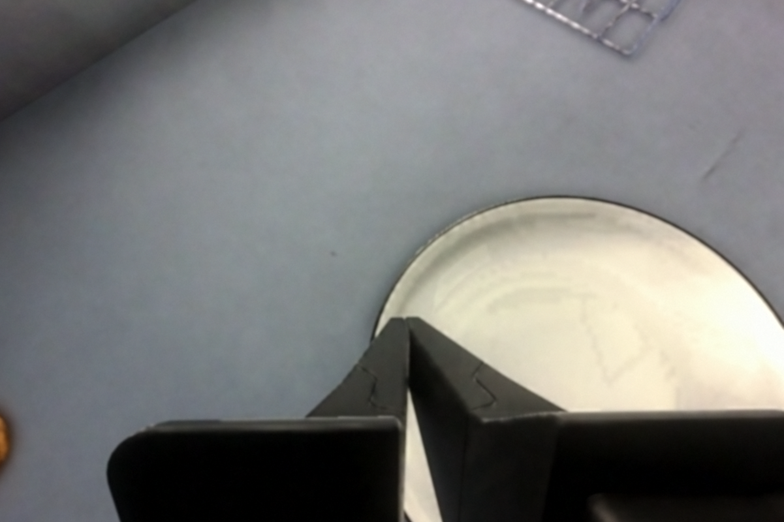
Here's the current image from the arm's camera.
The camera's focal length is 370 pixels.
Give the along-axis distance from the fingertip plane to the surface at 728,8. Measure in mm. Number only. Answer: 166
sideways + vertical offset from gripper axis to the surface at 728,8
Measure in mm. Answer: right: 209; up: 128
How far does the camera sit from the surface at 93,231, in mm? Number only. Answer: 254
